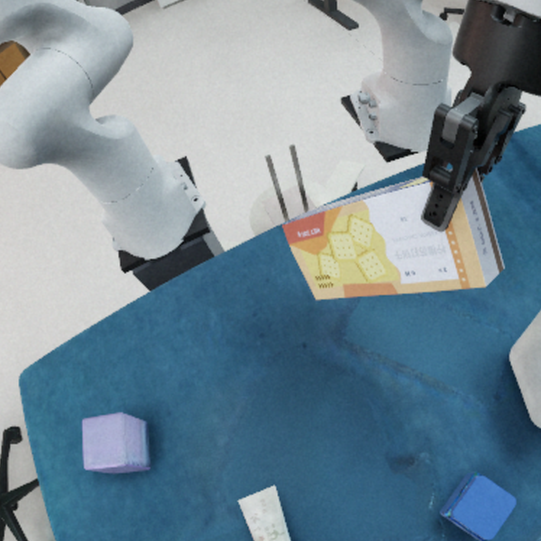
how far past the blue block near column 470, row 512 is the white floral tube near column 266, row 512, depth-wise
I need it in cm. 9.9
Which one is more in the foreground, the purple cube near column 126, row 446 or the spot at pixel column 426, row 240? spot at pixel column 426, row 240
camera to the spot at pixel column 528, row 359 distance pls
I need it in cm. 42.2
